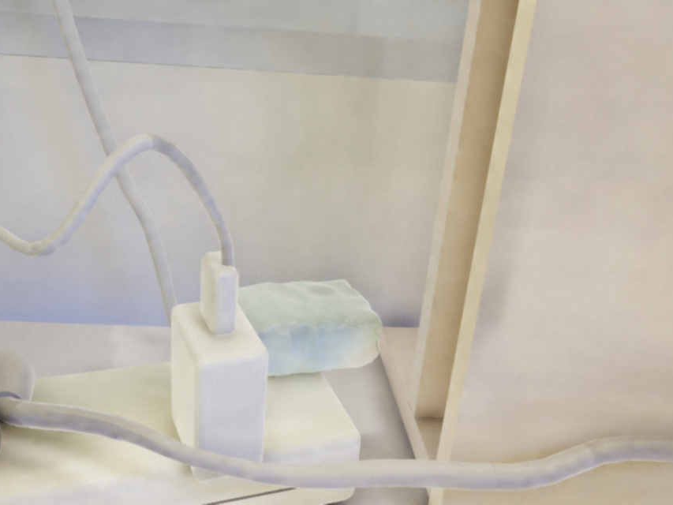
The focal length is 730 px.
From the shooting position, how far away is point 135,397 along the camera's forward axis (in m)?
0.26

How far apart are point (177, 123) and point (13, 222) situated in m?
0.09

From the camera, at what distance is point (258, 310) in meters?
0.27

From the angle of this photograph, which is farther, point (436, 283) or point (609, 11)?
point (436, 283)

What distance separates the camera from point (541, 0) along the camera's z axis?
0.616ft

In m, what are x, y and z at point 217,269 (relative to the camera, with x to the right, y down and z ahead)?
(-0.034, 0.005, 0.207)

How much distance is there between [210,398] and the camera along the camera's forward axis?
209mm

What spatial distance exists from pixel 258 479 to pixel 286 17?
0.642ft

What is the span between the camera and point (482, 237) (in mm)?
221

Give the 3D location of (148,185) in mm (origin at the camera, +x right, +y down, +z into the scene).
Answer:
(-85, -31, 329)

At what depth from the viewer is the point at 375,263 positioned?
35.7 centimetres

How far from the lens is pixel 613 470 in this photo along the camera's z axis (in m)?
0.26

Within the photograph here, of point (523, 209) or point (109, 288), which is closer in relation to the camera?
point (523, 209)

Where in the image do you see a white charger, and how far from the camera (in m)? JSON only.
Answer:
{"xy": [207, 417], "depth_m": 0.211}

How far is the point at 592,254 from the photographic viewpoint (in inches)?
8.65

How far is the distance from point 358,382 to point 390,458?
51 mm

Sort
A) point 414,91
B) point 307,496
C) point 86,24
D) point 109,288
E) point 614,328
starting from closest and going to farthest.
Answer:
point 614,328 → point 307,496 → point 86,24 → point 414,91 → point 109,288

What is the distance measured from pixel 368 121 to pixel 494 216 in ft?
0.42
